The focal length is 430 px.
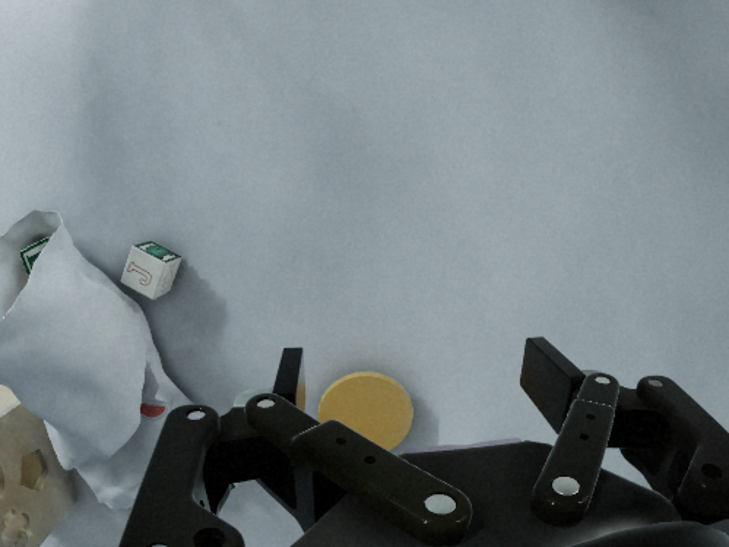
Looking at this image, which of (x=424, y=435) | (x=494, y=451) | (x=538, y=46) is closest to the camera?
(x=494, y=451)

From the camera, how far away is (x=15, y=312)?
0.18 meters

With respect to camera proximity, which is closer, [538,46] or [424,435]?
[538,46]

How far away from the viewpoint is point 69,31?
0.27 m

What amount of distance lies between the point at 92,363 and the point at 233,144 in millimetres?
179

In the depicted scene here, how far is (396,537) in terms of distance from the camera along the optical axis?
2.69 inches

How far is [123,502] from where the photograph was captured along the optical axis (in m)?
0.31

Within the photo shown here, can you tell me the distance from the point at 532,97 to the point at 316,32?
0.542 feet

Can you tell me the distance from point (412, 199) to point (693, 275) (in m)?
0.27

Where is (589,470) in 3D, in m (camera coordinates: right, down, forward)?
(0.046, 0.039, 0.073)

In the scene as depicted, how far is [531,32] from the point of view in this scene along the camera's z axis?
0.911ft

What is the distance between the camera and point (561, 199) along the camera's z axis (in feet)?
0.99

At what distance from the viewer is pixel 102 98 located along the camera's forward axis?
28.0 centimetres

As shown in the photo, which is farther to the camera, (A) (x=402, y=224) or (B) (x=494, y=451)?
(A) (x=402, y=224)

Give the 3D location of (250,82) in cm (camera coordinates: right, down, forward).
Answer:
(-8.0, -13.8, 28.2)

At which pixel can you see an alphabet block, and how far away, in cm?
[139,271], 27.6 cm

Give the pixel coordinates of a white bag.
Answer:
(105, 337)

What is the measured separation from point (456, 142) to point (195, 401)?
28.9cm

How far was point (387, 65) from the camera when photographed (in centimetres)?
28.2
